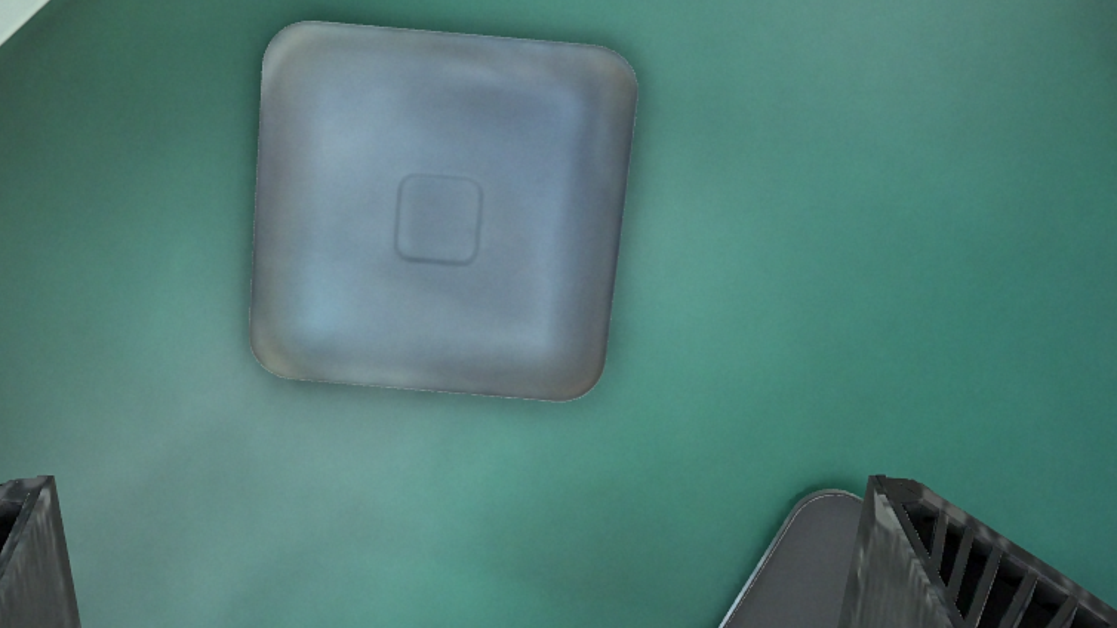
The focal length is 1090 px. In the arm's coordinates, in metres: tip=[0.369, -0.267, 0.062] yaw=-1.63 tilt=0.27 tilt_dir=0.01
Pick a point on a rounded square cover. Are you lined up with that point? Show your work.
Rounded square cover: at (494, 252)
Going straight down, the gripper lands at: (456, 266)
Error right in the picture: about 0.007 m
Error up in the picture: about 0.003 m
Picture right, in the arm's axes = (cos(yaw), sin(yaw)) = (cos(-1.63), sin(-1.63)) = (-0.059, -0.998)
Picture up, in the arm's axes = (-sin(yaw), cos(yaw)) = (0.998, -0.059)
Move = error right * picture right + error up * picture up = 0.007 * (-0.059, -0.998) + 0.003 * (0.998, -0.059) = (0.003, -0.007) m
New position = tip + move = (0.369, -0.267) + (0.003, -0.007) = (0.372, -0.274) m
Length of the move = sqrt(0.003^2 + (-0.007)^2) = 0.008 m
Lined up (within 0.02 m)? 0.008 < 0.02, so yes
